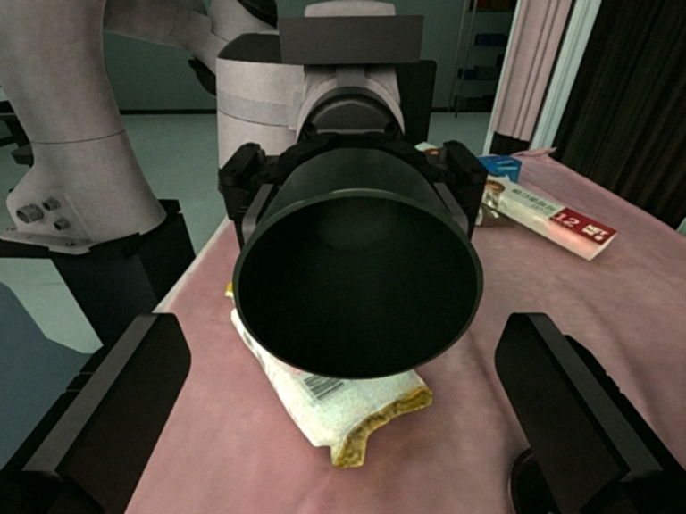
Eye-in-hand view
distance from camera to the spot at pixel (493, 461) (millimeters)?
233 mm
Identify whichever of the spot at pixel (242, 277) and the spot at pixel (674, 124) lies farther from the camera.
the spot at pixel (674, 124)
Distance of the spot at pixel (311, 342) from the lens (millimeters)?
127 mm
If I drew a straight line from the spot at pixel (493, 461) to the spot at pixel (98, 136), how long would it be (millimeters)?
561 mm
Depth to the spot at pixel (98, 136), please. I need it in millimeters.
424 mm
